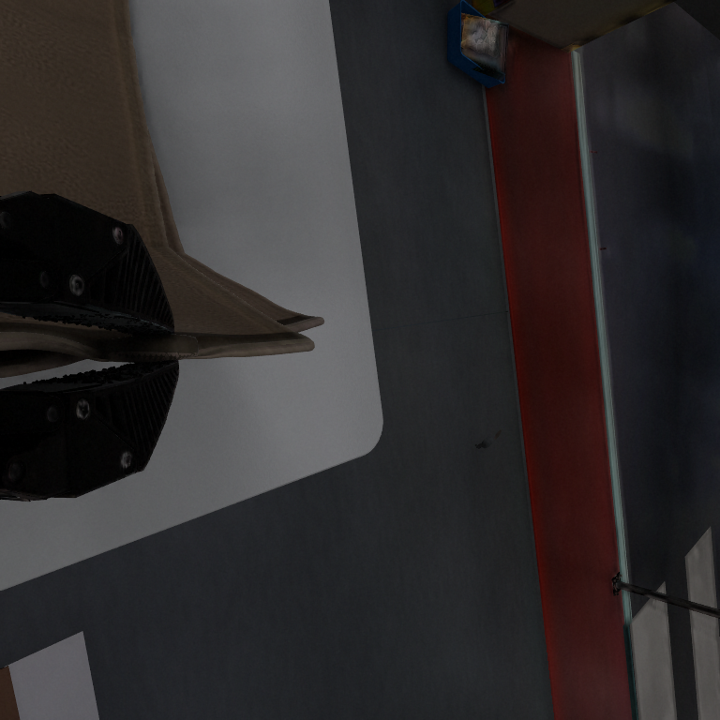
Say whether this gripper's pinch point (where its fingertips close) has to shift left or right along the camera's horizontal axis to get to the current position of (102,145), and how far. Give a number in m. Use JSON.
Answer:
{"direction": "left", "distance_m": 0.114}

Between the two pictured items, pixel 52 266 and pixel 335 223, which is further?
pixel 335 223

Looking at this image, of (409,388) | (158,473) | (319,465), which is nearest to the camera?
(158,473)

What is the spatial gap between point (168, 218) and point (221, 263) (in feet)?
0.322

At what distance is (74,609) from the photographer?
3.659ft

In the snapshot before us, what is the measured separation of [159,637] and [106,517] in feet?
3.247

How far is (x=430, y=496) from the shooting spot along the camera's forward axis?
1872mm

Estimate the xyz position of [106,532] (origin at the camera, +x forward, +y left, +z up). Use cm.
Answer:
(43.0, 20.6, -14.0)

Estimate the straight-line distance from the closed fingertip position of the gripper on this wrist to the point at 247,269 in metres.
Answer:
0.333

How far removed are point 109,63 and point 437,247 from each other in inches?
62.93

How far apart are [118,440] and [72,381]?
0.022 metres

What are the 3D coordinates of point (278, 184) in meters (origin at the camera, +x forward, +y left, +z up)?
(0.543, 0.083, 0.181)

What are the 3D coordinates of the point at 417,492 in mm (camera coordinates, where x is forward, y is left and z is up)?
(1828, -200, -459)

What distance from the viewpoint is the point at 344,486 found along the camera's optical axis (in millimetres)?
1612

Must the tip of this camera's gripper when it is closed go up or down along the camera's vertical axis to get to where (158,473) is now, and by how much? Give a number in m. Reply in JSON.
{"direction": "down", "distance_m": 0.103}

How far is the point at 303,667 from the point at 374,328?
40.01 inches

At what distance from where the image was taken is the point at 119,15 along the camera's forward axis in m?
0.434

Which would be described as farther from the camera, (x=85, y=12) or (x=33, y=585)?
(x=33, y=585)

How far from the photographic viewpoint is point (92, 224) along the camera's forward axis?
134 millimetres

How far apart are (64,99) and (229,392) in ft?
0.872

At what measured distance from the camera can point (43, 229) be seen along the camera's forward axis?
115 millimetres

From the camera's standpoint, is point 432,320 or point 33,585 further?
point 432,320

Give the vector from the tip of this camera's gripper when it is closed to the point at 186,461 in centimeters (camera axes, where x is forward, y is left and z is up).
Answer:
(27.6, 8.1, -9.6)

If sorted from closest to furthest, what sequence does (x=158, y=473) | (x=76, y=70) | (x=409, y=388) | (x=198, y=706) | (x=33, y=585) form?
(x=76, y=70)
(x=158, y=473)
(x=33, y=585)
(x=198, y=706)
(x=409, y=388)

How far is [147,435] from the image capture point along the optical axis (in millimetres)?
161

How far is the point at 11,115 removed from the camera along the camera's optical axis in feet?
1.166

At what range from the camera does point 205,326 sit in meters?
0.244
